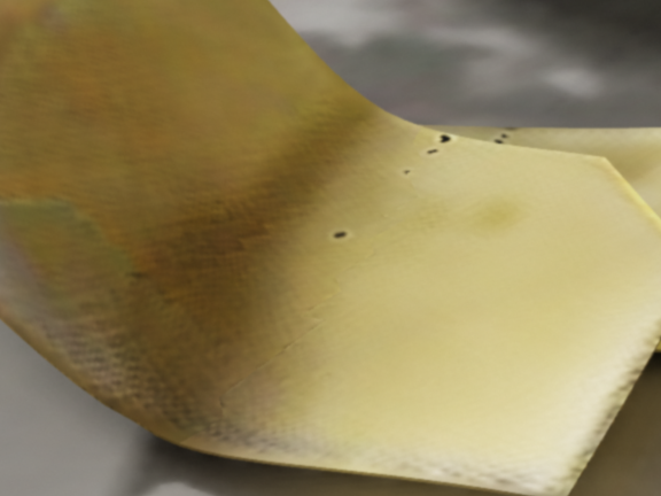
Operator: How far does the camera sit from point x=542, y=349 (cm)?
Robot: Somewhere near 15.0 centimetres.
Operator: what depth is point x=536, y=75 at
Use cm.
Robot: The camera is 23.4 centimetres from point x=536, y=75.
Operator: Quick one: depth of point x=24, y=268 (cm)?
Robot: Around 15.4 centimetres.
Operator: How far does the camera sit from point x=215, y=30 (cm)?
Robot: About 19.1 centimetres from the camera.
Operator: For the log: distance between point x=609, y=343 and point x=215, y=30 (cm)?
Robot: 7.3 centimetres or so.
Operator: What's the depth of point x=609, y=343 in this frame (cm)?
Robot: Estimated at 14.9 centimetres.
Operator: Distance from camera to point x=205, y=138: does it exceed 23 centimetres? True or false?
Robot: False.
